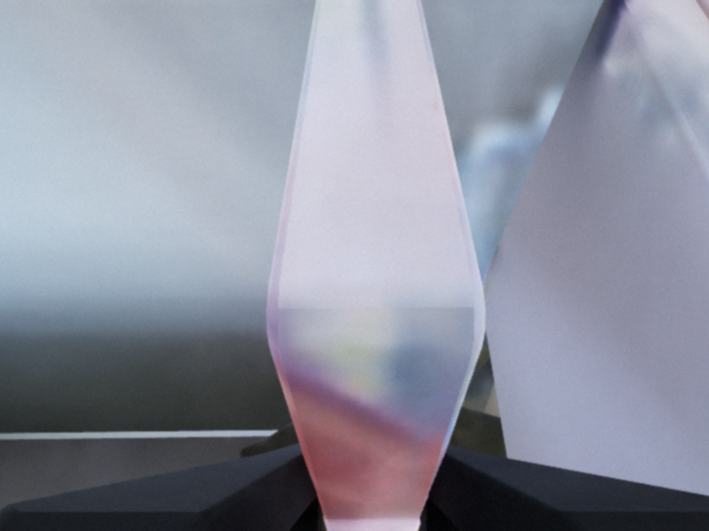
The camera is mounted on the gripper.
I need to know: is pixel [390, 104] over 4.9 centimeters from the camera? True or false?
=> true
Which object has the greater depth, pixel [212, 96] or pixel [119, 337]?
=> pixel [119, 337]
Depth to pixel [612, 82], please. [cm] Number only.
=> 13.8
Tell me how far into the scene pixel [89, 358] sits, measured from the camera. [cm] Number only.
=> 59.4
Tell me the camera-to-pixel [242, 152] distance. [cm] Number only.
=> 37.8
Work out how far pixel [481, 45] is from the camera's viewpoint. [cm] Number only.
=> 31.5
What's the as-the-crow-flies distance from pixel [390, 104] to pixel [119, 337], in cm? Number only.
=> 57.7
